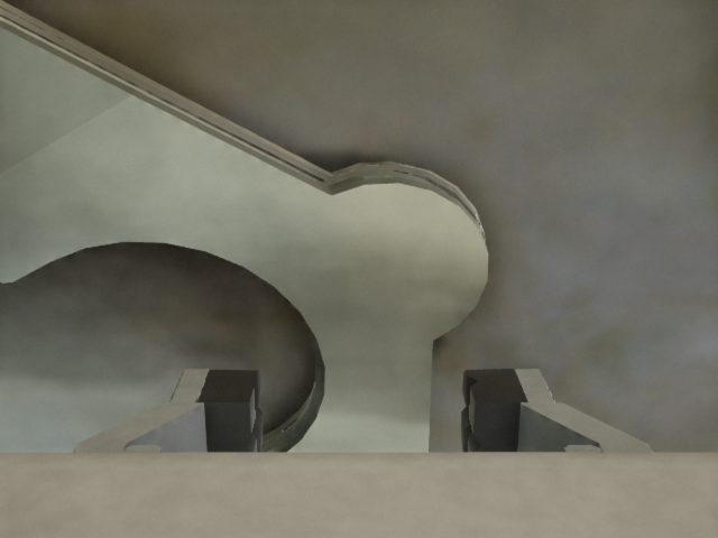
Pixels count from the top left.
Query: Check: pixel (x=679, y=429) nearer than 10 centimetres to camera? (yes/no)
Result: no
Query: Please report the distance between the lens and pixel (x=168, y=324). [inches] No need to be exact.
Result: Maybe 7 inches.
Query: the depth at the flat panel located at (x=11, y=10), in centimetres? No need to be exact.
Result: 14 centimetres, roughly.
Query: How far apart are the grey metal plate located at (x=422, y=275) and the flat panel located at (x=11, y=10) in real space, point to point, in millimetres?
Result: roughly 81 millimetres
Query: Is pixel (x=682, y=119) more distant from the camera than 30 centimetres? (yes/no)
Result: no
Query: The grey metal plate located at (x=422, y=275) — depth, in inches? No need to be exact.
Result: It's 6 inches away.
